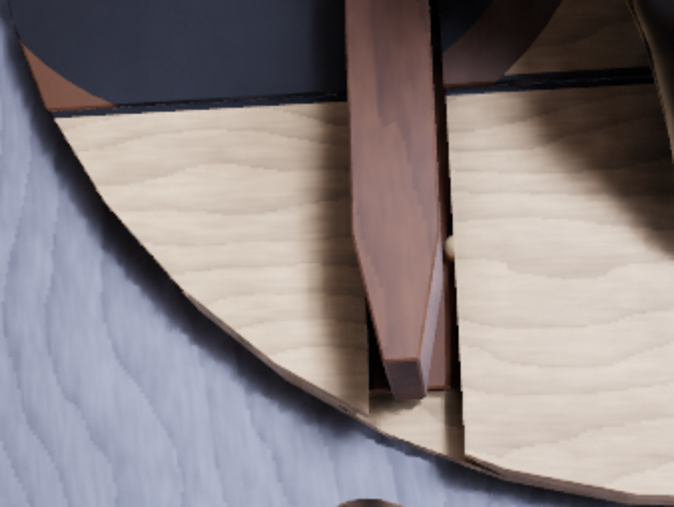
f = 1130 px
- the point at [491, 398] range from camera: 5.4 in
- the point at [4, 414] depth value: 6.1 in
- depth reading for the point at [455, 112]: 5.9 in
